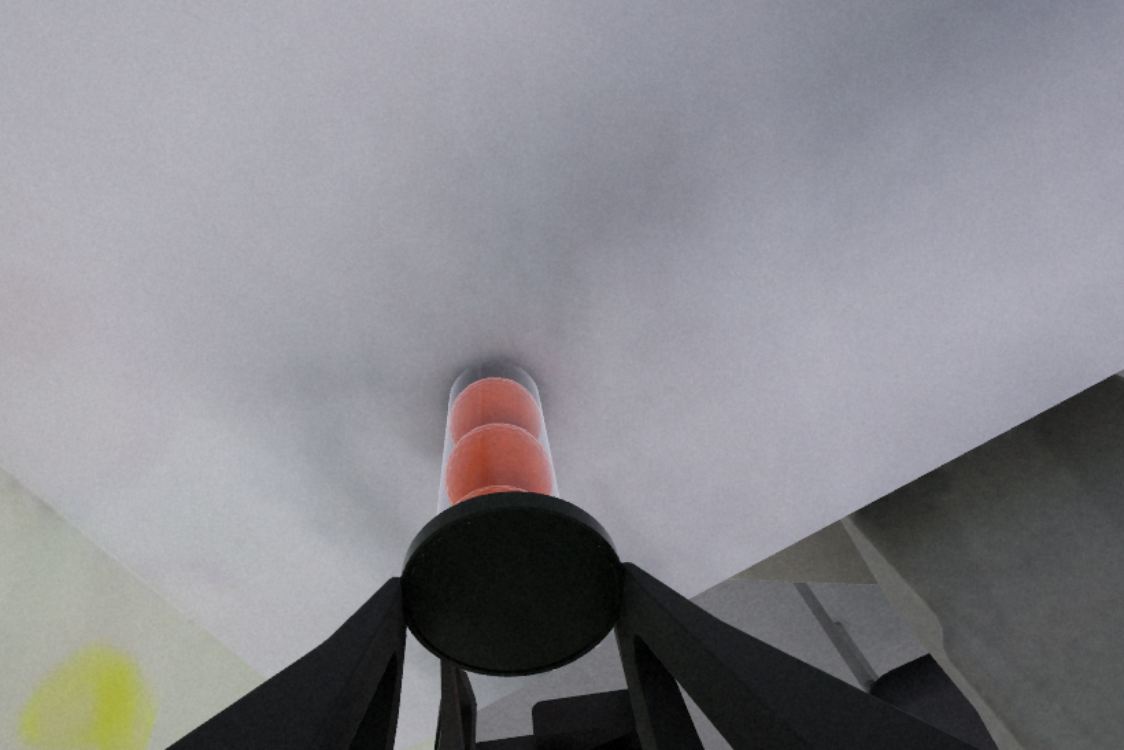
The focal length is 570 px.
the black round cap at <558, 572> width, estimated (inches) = 2
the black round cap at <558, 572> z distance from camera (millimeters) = 115
